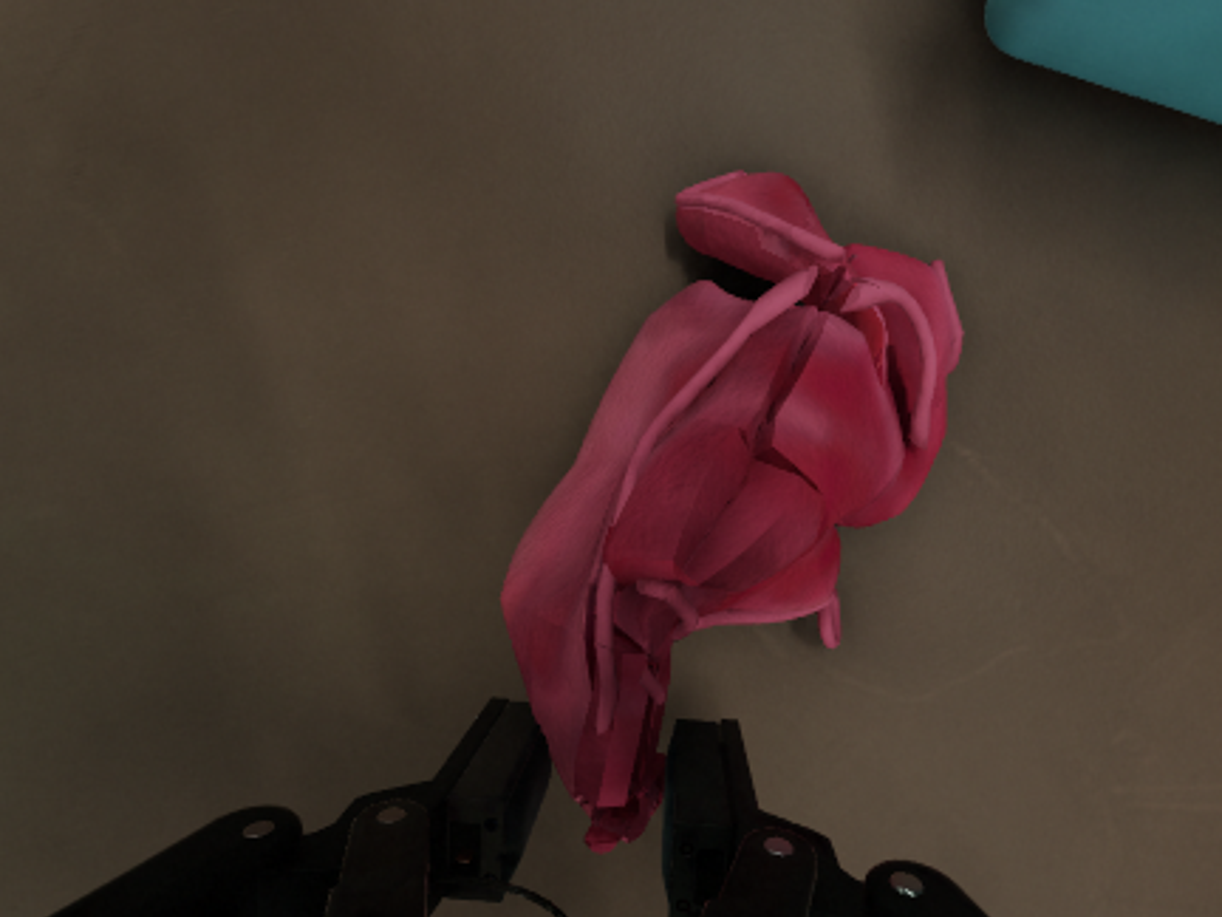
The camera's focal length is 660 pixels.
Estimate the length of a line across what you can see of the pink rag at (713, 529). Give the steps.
Actual size ≈ 13.9 cm
Edge pixels: (585, 810), (843, 246)
Size in the image = √((843 − 585)² + (810 − 246)²) = 620 px
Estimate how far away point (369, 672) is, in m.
0.220
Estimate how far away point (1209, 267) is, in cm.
19.6
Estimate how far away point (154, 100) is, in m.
0.210
